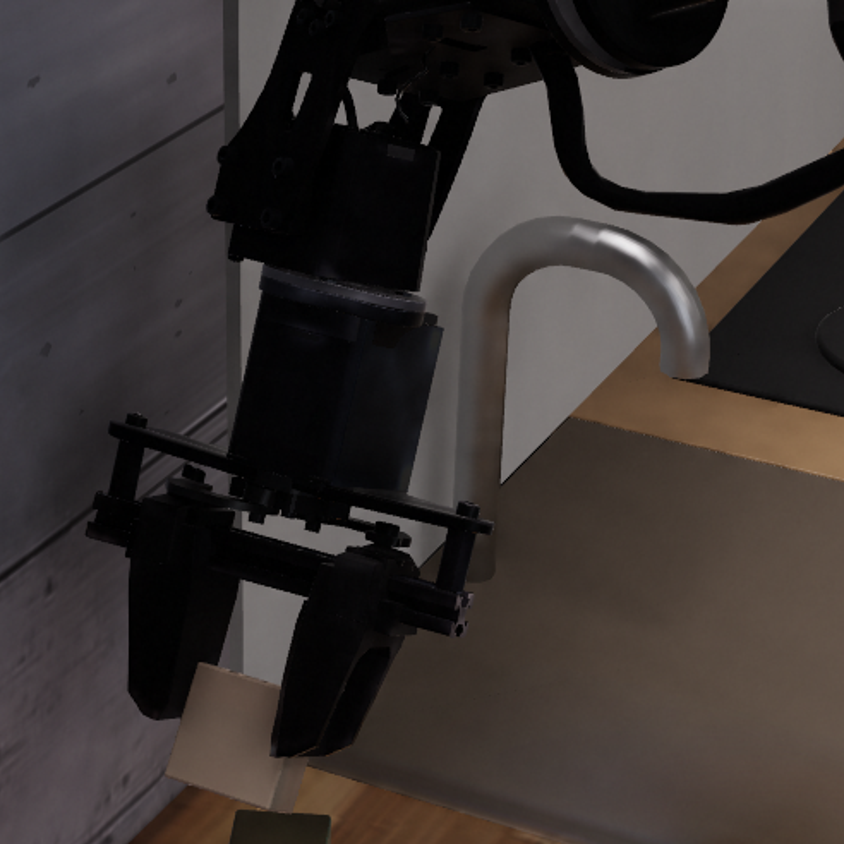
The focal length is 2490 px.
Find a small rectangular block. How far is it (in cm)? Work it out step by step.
Location: (225, 704)
Endpoints: (226, 797), (263, 679)
Span in pixels = √((263 − 226)² + (797 − 679)²) = 124 px
True span ≈ 2.9 cm
Distance = focal length × true span / span in pixels = 2490 × 2.9 / 124 = 58.2 cm
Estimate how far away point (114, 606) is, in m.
0.691
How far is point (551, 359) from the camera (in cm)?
94.6
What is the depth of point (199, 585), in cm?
59.1
